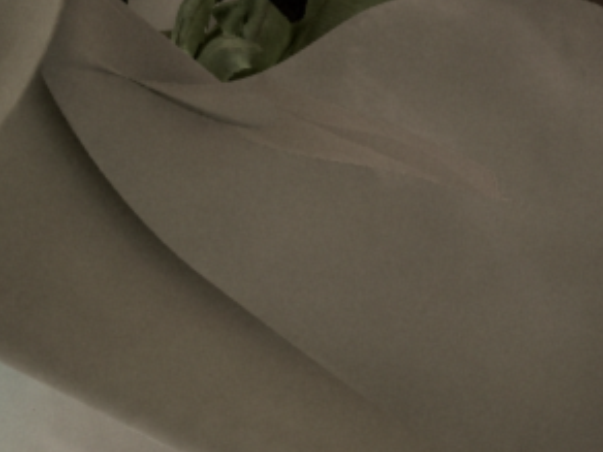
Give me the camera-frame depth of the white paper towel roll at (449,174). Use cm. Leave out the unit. 38.2
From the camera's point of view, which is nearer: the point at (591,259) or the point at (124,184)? point at (124,184)
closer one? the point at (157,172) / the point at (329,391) point at (157,172)
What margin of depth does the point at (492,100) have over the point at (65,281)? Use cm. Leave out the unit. 9.3
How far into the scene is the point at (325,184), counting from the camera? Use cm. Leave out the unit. 35.0
